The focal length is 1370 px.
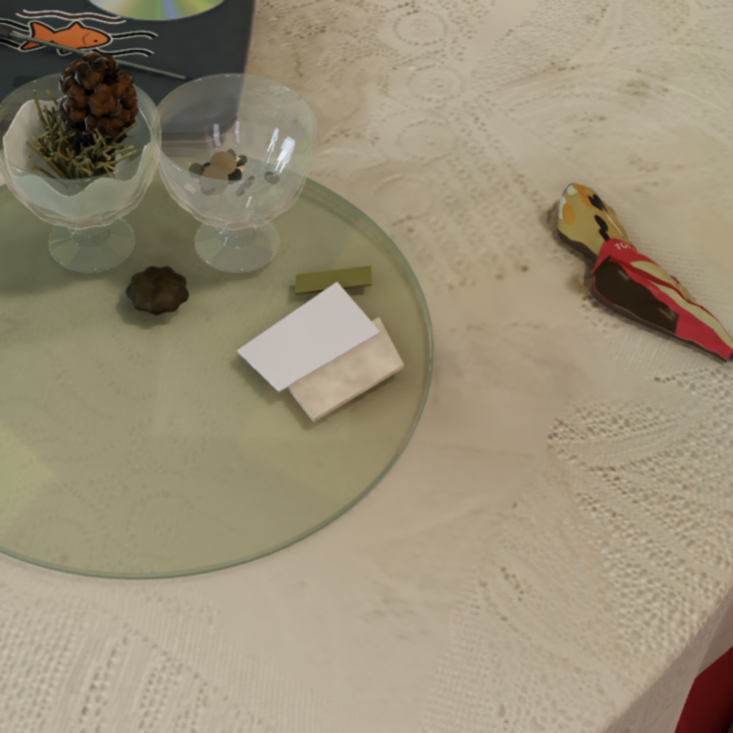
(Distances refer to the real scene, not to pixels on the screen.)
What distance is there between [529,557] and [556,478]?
0.057 meters

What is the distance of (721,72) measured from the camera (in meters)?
1.030

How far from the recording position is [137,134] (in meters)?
0.831

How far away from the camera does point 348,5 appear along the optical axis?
3.487ft

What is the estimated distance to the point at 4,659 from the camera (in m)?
0.694

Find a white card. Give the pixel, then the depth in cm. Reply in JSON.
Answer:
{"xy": [289, 353], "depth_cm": 81.5}

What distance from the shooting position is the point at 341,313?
0.838 m

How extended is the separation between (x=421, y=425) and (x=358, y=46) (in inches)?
14.14

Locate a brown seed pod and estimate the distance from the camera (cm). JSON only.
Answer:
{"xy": [151, 295], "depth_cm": 82.7}

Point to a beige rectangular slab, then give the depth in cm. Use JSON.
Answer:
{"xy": [324, 387], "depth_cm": 80.2}

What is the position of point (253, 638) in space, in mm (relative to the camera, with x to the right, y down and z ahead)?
(-59, 141, 709)

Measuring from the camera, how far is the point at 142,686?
689mm

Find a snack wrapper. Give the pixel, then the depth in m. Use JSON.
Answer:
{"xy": [598, 237], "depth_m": 0.887}

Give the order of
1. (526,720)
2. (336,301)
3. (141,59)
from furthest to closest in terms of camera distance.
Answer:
(141,59)
(336,301)
(526,720)

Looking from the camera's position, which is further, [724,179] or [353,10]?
[353,10]

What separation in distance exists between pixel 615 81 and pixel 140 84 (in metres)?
0.350

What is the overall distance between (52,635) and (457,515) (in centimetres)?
22.8

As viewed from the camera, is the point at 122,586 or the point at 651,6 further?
the point at 651,6

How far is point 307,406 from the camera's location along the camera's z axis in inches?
31.21

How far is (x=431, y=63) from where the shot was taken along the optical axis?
40.27 inches

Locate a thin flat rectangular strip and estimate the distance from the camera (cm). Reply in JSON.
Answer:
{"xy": [355, 279], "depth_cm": 86.2}

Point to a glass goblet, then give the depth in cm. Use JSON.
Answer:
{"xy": [260, 170], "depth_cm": 85.9}

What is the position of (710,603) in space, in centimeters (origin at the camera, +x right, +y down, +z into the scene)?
(18.6, 12.8, 73.8)
